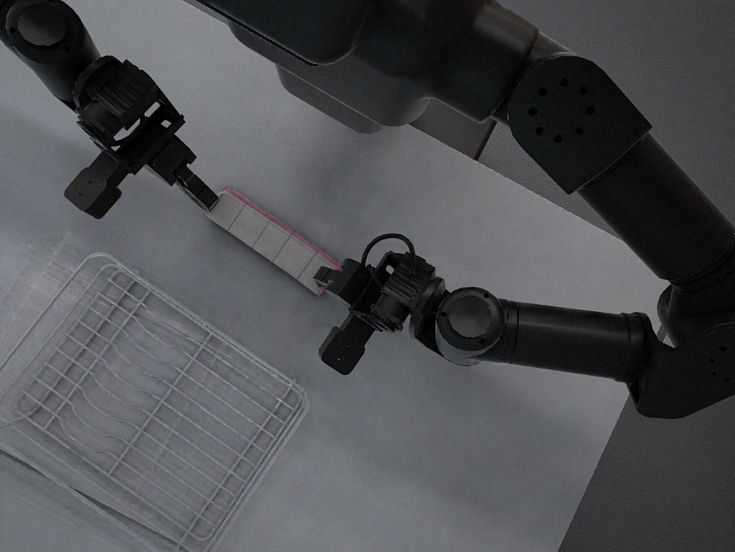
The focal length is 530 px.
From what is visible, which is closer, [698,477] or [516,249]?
[516,249]

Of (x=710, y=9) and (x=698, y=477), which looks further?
(x=710, y=9)

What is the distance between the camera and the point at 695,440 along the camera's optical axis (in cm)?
168.7

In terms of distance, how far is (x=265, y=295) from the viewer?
0.904m

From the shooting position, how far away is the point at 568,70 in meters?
0.436

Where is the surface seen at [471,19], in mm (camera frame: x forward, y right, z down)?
(461, 90, -221)

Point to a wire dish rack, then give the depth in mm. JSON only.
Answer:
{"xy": [133, 276], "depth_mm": 842}

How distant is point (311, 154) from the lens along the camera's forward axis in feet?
3.063

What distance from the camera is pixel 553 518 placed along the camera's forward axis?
901 millimetres

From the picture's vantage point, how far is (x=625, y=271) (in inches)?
37.52

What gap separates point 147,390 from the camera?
0.875 meters

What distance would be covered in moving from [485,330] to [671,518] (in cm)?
151.7

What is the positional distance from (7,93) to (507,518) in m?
1.112

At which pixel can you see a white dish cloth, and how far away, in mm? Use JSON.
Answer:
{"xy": [248, 229], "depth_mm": 892}

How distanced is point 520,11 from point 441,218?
4.006ft

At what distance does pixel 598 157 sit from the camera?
458 millimetres

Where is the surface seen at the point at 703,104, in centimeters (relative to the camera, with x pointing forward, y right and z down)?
(180.4, 113.9, -58.0)

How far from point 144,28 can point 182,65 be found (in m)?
0.095

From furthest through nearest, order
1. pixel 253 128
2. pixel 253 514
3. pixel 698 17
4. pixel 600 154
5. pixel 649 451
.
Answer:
pixel 698 17
pixel 649 451
pixel 253 128
pixel 253 514
pixel 600 154
